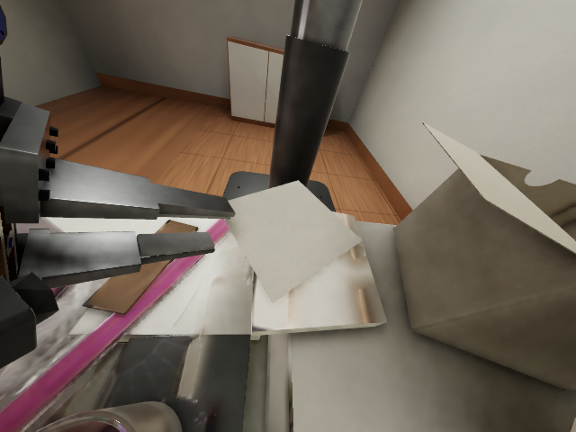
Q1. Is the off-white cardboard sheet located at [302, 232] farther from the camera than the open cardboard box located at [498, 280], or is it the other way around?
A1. The off-white cardboard sheet.

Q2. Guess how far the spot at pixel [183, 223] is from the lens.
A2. Roughly 28.6 centimetres.

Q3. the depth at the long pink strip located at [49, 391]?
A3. Roughly 14.7 centimetres.

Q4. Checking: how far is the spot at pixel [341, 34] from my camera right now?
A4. Roughly 35.5 centimetres.

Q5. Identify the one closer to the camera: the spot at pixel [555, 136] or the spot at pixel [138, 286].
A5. The spot at pixel [138, 286].

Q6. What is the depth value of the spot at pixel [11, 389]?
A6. Roughly 16.1 centimetres.

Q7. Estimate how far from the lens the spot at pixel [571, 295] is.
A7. Roughly 6.7 centimetres.

